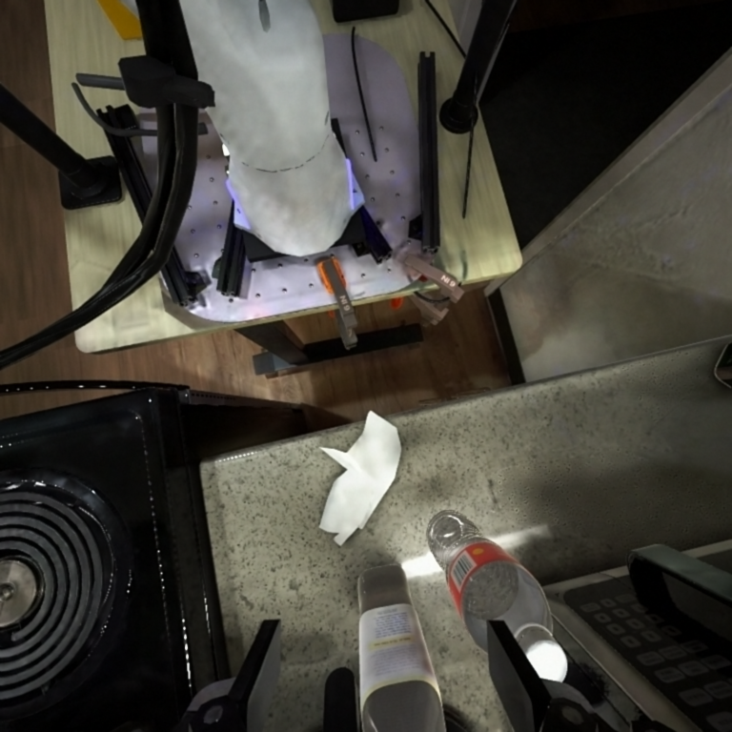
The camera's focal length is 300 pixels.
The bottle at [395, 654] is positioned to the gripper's right.
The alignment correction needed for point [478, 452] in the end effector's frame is fourteen centimetres to the right and four centimetres up.
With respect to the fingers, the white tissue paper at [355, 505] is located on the left.
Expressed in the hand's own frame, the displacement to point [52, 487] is thirty-five centimetres to the left, one centimetre up and nineteen centimetres forward.
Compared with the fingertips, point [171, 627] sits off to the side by twenty centimetres to the left.
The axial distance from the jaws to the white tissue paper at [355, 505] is twenty-three centimetres.
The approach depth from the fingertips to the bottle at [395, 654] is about eleven centimetres.
